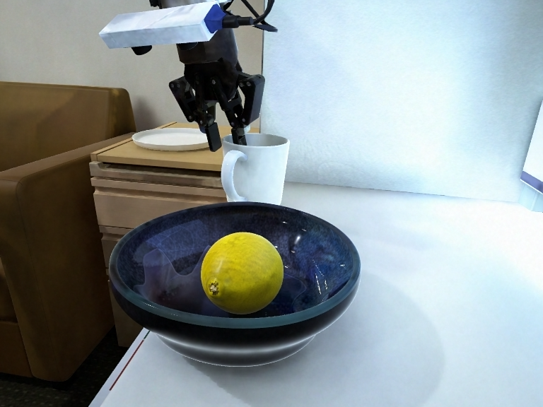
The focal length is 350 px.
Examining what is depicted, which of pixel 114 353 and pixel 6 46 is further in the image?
pixel 6 46

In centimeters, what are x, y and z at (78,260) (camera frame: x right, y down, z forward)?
(-57.5, 17.0, 103.7)

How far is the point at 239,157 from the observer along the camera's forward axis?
1.428 ft

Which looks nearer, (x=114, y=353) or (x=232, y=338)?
(x=232, y=338)

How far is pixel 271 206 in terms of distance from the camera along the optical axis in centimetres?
35.0

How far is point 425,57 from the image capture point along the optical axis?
533 millimetres

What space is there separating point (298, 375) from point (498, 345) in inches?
6.52

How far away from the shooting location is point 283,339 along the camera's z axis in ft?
0.626

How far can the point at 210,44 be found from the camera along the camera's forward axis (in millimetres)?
395

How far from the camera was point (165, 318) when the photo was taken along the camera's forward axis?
0.615 feet

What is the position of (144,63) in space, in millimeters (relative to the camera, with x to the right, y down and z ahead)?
(-561, -621, 1539)

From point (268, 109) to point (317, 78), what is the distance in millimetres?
94

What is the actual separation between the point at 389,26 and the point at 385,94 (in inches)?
3.86

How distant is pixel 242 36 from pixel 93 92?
0.631 metres

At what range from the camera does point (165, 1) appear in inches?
14.77

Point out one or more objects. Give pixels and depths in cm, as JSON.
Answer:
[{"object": "yellow lemon", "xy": [237, 276], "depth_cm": 24.6}, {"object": "white plate", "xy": [200, 138], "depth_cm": 111.8}]

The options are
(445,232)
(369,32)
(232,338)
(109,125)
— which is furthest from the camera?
(109,125)

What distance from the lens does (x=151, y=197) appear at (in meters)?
0.927
